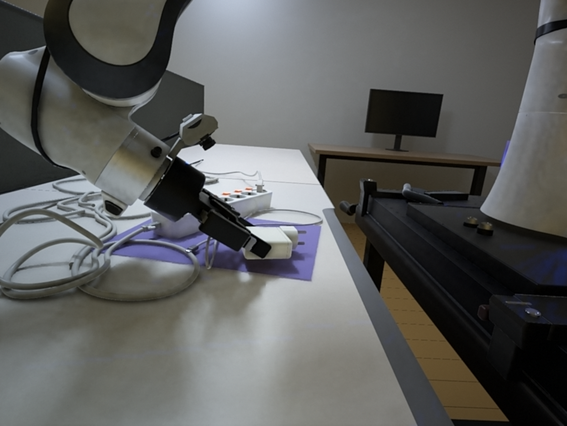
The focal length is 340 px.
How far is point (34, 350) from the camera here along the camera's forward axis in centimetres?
29.2

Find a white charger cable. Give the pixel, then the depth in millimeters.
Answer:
(268, 210), 778 millimeters

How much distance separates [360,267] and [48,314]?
394 millimetres

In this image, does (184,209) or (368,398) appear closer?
(368,398)

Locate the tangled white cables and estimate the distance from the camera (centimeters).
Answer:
(98, 244), 41.9 centimeters

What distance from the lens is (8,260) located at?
45.4cm

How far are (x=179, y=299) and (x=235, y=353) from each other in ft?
0.37

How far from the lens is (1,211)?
0.65m

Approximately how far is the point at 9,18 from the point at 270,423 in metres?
0.97

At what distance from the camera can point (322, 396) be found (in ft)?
0.87

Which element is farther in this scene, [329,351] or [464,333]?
[464,333]

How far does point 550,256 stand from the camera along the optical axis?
362mm

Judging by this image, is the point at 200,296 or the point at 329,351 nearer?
the point at 329,351

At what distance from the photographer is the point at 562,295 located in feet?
0.96

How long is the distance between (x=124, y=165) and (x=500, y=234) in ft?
1.50

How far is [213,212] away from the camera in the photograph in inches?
15.71

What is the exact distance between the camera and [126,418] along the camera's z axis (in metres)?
0.23

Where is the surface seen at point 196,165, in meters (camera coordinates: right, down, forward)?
(-0.357, -0.195, 1.405)

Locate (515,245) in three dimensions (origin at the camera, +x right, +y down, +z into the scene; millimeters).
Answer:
(265, 37, 391)
